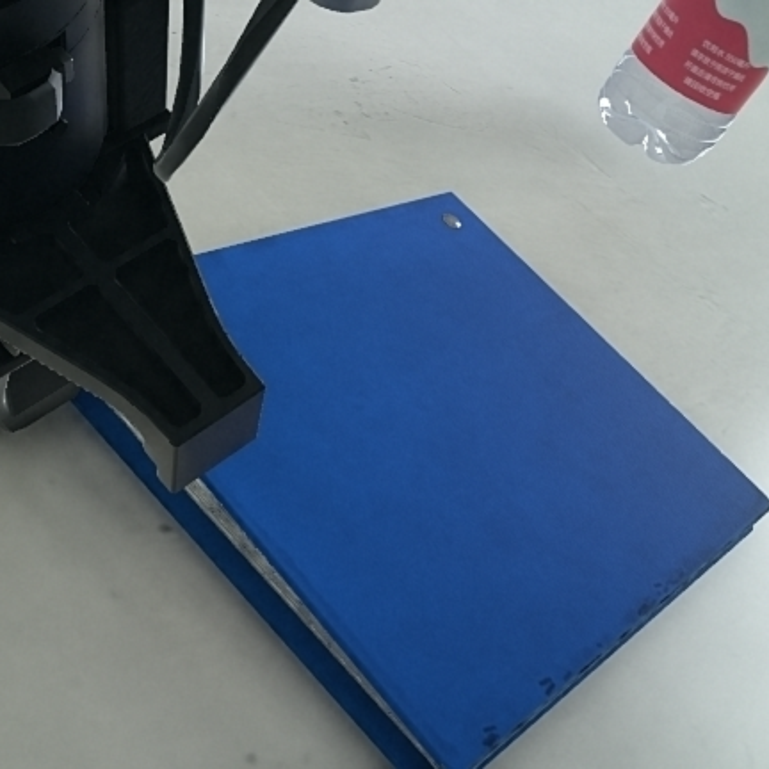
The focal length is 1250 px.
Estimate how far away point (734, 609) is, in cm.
36.7
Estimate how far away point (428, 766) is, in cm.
27.5
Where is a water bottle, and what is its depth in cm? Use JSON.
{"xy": [702, 54], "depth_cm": 57.1}
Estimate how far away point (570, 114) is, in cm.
61.4
